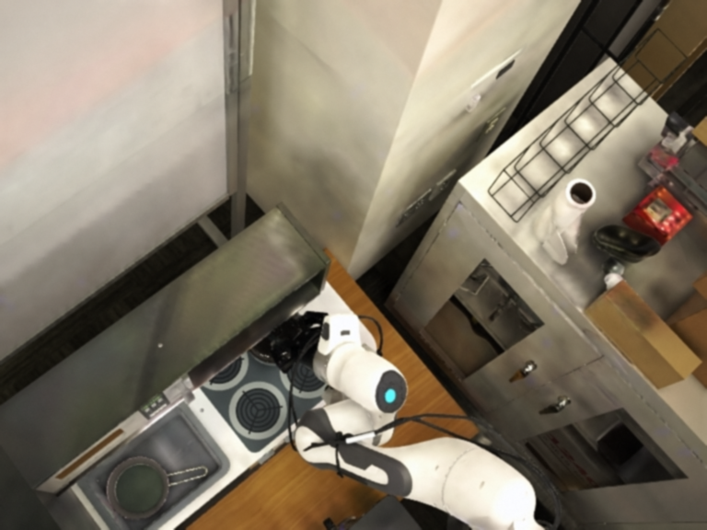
In this picture, how far from the camera is the carton at 660,354? Answer: approx. 5.0 ft
Going by depth from the camera, is the cabinet door at 631,444 the nearer one relative to the point at 407,465? Yes or no? Answer: no
how far is it the point at 379,406 to the point at 121,518 Answer: approx. 2.2 ft
Estimate depth: the white cylinder at 574,199. Answer: approx. 4.9 ft
What is the distance between the camera and the pan at 129,486? Answer: approx. 5.6 ft
